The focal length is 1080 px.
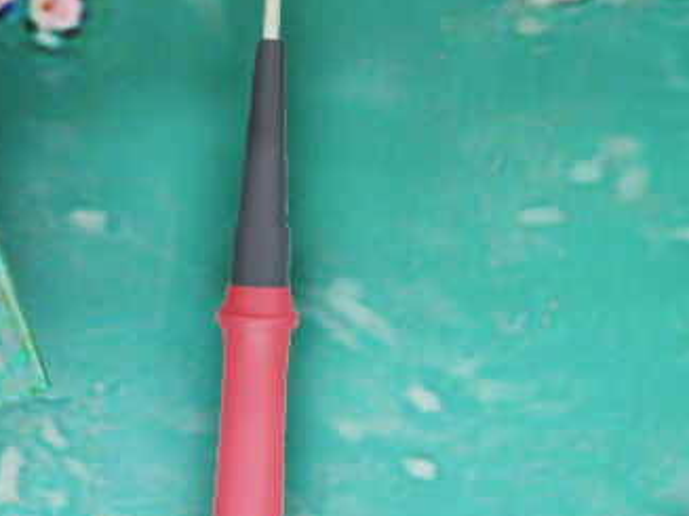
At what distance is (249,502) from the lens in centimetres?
13.9

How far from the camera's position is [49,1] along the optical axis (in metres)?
0.142

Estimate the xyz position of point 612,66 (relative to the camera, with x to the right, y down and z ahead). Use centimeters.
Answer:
(3.5, -2.5, 14.8)

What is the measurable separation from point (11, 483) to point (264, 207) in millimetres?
53

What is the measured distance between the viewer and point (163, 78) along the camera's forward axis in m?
0.144

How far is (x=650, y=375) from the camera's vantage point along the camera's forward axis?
15.2cm

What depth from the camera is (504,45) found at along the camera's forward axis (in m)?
0.147

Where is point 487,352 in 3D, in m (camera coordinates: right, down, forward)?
(0.020, 0.013, 0.150)

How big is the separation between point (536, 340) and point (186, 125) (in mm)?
56

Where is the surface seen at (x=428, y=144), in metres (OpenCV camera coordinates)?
(0.011, -0.015, 0.147)

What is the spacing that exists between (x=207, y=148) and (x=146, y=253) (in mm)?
16

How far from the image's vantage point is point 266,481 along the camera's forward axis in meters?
0.140

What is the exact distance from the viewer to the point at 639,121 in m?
0.149

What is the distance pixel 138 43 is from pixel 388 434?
0.063 meters

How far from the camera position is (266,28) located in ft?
0.450

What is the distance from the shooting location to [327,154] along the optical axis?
0.479 feet

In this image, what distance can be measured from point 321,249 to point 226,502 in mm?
36
